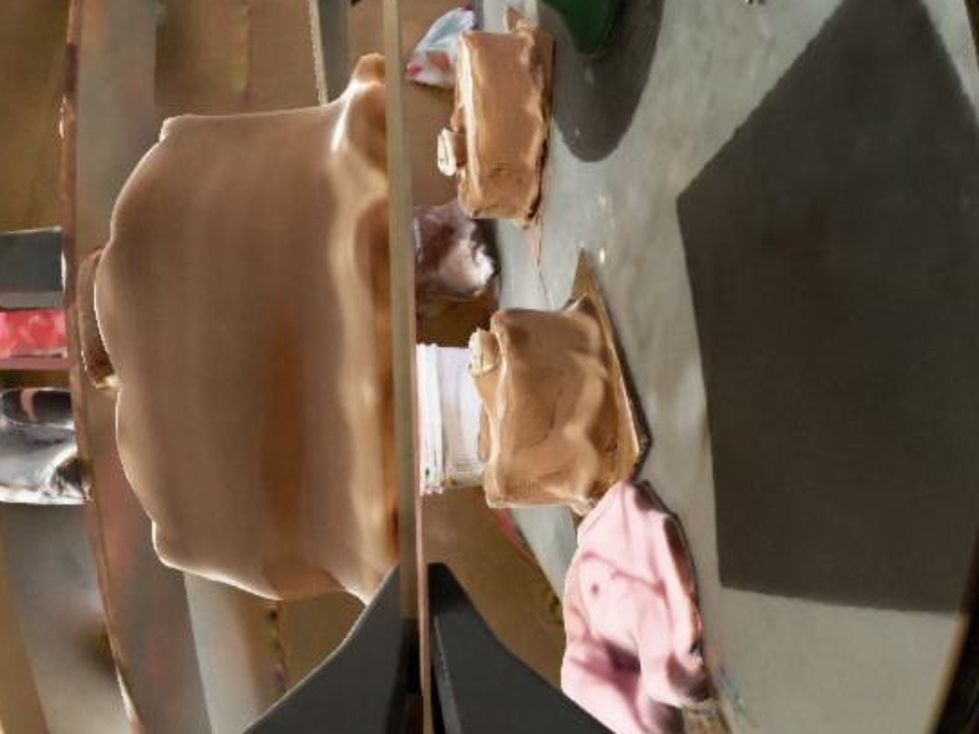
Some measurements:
lateral move to align with the pink cloth seen at (627,604):
Right: 10.9 cm.
axial distance tip to the pink cloth seen at (627,604):
15.1 cm.
Image-frame vertical shift to point the jaws at the pink cloth seen at (627,604):
Down.
